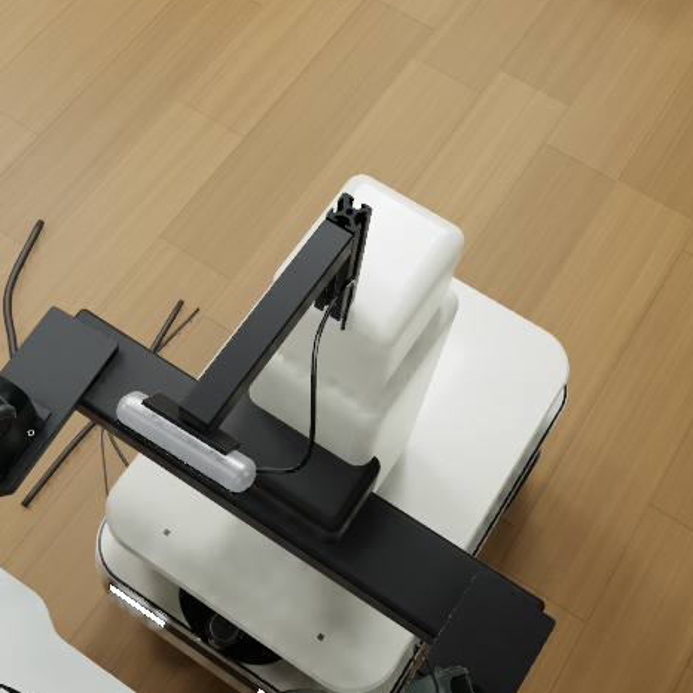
range to point (326, 329): 1.12 meters
point (506, 629) depth estimate: 1.30 meters
point (125, 375) z distance from camera: 1.42 meters
closest between point (195, 348) and point (200, 540): point (200, 540)
depth at point (689, 324): 2.42 meters
measured depth of point (39, 472): 2.15 meters
spatial distance point (200, 540) to point (689, 324): 1.29 meters
